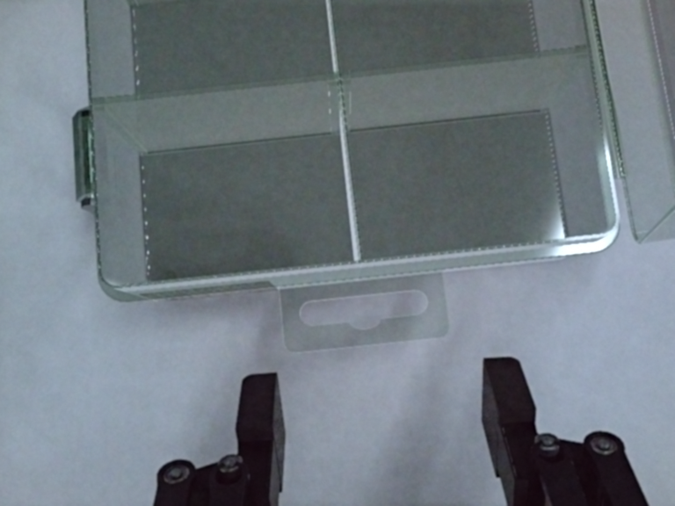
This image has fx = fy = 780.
From the viewpoint of this photo, pixel (573, 415) is 22.2 centimetres away.
From the viewpoint of this photo, pixel (32, 376) is 22.9 centimetres away.
From the viewpoint of this photo, pixel (320, 319) is 22.9 centimetres away.
From the viewpoint of this photo, pixel (61, 498) is 22.3 centimetres away.
From the viewpoint of this photo, pixel (620, 353) is 22.5 centimetres away.
From the viewpoint of this photo, pixel (394, 417) is 22.4 centimetres away.
Pixel (341, 451) has a depth from the camera of 22.2 centimetres.
The Euclidean distance from pixel (32, 376) to pixel (620, 353) measures 17.2 centimetres.
